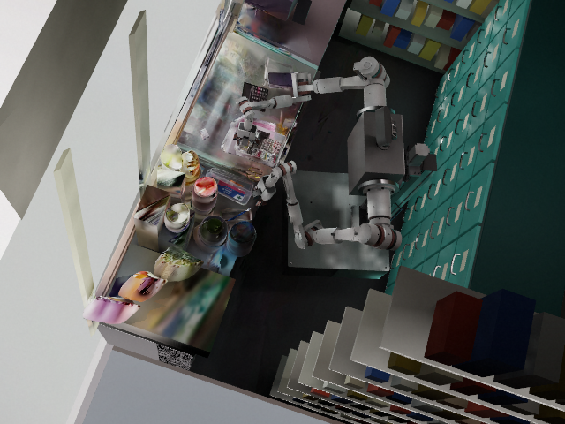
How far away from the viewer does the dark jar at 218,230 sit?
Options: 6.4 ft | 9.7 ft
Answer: 9.7 ft
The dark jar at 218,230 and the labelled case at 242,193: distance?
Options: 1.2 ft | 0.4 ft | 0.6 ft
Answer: 1.2 ft
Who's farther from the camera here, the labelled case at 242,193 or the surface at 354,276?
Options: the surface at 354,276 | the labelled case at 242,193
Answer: the surface at 354,276
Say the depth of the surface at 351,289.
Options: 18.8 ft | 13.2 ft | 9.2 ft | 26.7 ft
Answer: 13.2 ft
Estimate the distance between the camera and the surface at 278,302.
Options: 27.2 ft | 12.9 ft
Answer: 12.9 ft
